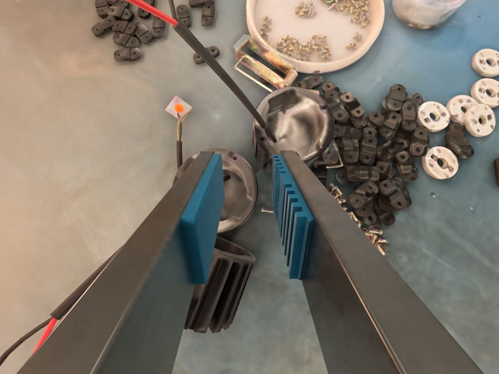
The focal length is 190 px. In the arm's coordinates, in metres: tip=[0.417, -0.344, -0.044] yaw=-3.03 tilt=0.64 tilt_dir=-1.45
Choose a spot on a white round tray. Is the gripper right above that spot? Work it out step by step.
White round tray: pixel (339, 40)
Going straight down, the gripper lands at: (248, 185)
Error right in the image: about 0.082 m
Error up in the image: about 0.135 m
Image right, in the arm's axes = (cos(yaw), sin(yaw)) = (cos(-3.03), sin(-3.03)) = (-0.994, -0.111)
Image up, in the arm's axes = (-sin(yaw), cos(yaw)) = (0.111, -0.994)
Move = error right * image right + error up * image up = 0.082 * (-0.994, -0.111) + 0.135 * (0.111, -0.994) = (-0.067, -0.143) m
Goal = tip + move = (0.417, -0.344) + (-0.067, -0.143) = (0.350, -0.487) m
Distance to move = sqrt((-0.067)^2 + (-0.143)^2) = 0.158 m
Lined up (within 0.02 m)? 0.158 >= 0.02, so no
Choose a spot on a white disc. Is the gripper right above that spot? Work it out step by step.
White disc: pixel (438, 152)
Going straight down, the gripper lands at: (248, 185)
Error right in the image: about 0.148 m
Error up in the image: about 0.030 m
Image right, in the arm's axes = (cos(yaw), sin(yaw)) = (cos(-3.03), sin(-3.03)) = (-0.994, -0.111)
Image up, in the arm's axes = (-sin(yaw), cos(yaw)) = (0.111, -0.994)
Move = error right * image right + error up * image up = 0.148 * (-0.994, -0.111) + 0.030 * (0.111, -0.994) = (-0.144, -0.046) m
Goal = tip + move = (0.417, -0.344) + (-0.144, -0.046) = (0.273, -0.390) m
Distance to move = sqrt((-0.144)^2 + (-0.046)^2) = 0.151 m
Lined up (within 0.02 m)? 0.151 >= 0.02, so no
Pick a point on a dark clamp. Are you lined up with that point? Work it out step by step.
Dark clamp: pixel (361, 198)
Going straight down, the gripper lands at: (248, 185)
Error right in the image: about 0.082 m
Error up in the image: about -0.006 m
Image right, in the arm's axes = (cos(yaw), sin(yaw)) = (cos(-3.03), sin(-3.03)) = (-0.994, -0.111)
Image up, in the arm's axes = (-sin(yaw), cos(yaw)) = (0.111, -0.994)
Move = error right * image right + error up * image up = 0.082 * (-0.994, -0.111) + (-0.006) * (0.111, -0.994) = (-0.082, -0.003) m
Goal = tip + move = (0.417, -0.344) + (-0.082, -0.003) = (0.335, -0.347) m
Distance to move = sqrt((-0.082)^2 + (-0.003)^2) = 0.082 m
Lined up (within 0.02 m)? 0.082 >= 0.02, so no
